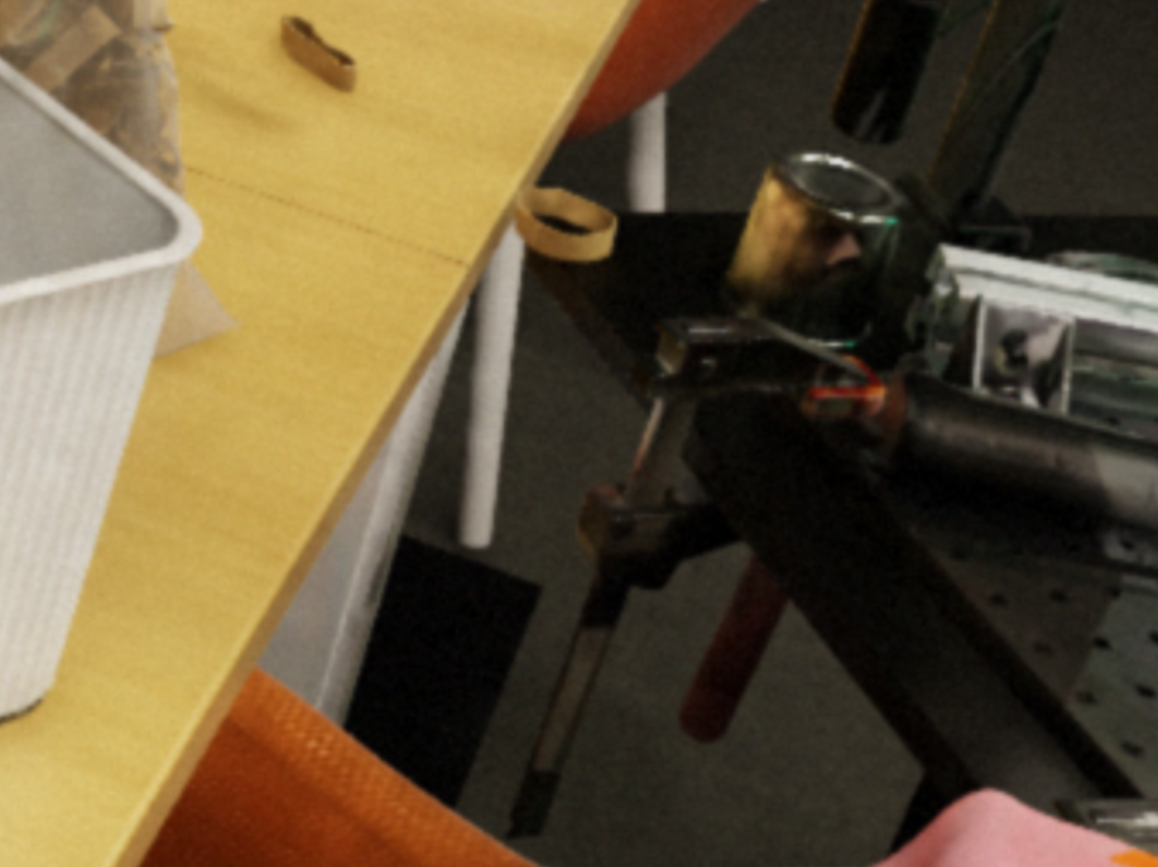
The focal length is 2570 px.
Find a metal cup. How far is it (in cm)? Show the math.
Location: (841, 224)
Endpoints: (747, 219), (886, 271)
Size in pixels = sqrt((886 - 747)^2 + (271 - 219)^2) = 148 px
Physical size ≈ 5.9 cm
Depth = focal length * physical size / size in pixels = 2570 * 5.9 / 148 = 102.5 cm
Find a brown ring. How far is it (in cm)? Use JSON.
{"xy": [532, 238], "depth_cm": 105.9}
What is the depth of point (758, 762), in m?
2.038
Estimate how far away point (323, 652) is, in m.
1.080
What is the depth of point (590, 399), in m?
2.474
